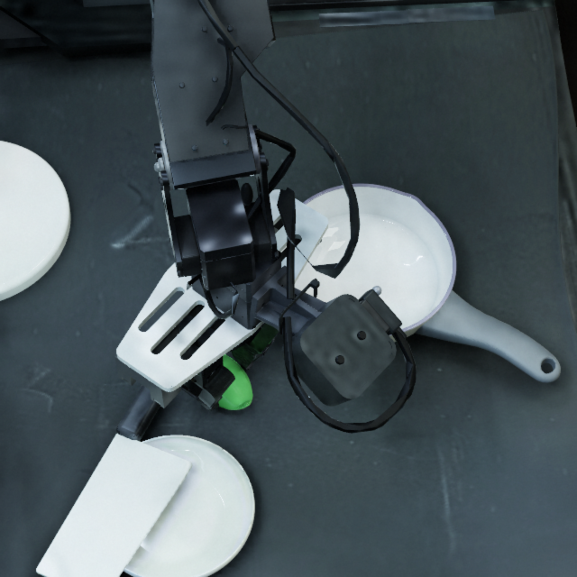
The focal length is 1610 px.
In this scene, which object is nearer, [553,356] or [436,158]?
[553,356]

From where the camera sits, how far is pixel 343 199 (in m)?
1.086

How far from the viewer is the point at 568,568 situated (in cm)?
96.4

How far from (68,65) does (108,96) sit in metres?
0.045

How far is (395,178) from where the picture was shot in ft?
3.719

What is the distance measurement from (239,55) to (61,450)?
1.058ft

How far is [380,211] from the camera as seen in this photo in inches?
43.07

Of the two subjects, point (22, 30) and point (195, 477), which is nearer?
point (195, 477)

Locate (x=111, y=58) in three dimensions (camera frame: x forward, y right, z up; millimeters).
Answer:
(1199, -132, 172)

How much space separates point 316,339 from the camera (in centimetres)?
87.5

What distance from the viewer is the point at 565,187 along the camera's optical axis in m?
1.129

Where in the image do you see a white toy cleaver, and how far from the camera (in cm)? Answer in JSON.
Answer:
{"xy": [108, 539], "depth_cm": 95.6}

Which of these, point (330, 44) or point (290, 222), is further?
point (330, 44)

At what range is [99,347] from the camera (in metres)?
1.053

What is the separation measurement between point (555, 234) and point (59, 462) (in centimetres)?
37.1

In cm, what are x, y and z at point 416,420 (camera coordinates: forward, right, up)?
(102.2, 8.1, -8.4)

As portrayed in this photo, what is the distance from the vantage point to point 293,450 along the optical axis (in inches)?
39.75

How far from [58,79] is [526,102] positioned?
344mm
